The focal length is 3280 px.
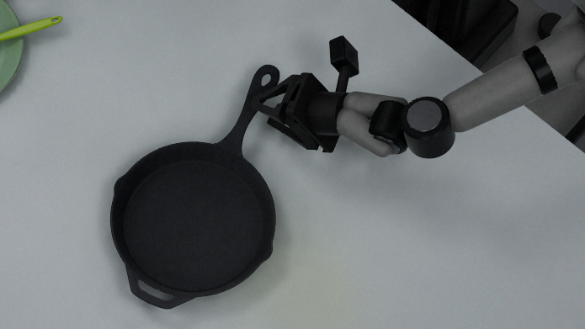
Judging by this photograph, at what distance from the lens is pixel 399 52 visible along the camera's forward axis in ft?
14.576

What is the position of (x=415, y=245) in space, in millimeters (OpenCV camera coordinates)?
(163, 107, 4344)

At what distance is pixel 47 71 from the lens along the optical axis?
14.493 feet

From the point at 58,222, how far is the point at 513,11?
3.121 feet

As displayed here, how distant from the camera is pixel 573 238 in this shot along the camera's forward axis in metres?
4.354

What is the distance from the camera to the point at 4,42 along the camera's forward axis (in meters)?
4.426

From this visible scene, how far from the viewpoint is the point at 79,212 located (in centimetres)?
434.6

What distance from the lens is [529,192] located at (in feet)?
14.355

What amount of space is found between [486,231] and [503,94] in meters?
0.241

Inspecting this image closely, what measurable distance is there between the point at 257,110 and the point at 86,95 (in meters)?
0.235

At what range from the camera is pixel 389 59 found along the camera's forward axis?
4439mm

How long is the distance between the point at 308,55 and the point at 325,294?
34.2cm

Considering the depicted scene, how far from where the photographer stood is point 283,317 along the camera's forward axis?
14.114 feet

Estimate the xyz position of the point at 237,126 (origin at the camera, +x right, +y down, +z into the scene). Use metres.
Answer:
(-0.073, -0.050, 4.354)

